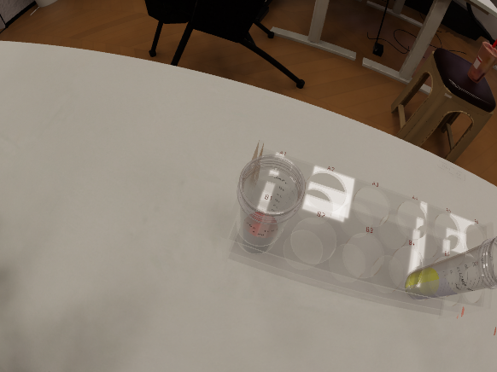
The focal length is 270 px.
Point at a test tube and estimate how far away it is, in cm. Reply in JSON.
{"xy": [265, 204], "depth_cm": 17.4}
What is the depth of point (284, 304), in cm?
19.8
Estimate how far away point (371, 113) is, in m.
1.165
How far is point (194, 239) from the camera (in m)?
0.228
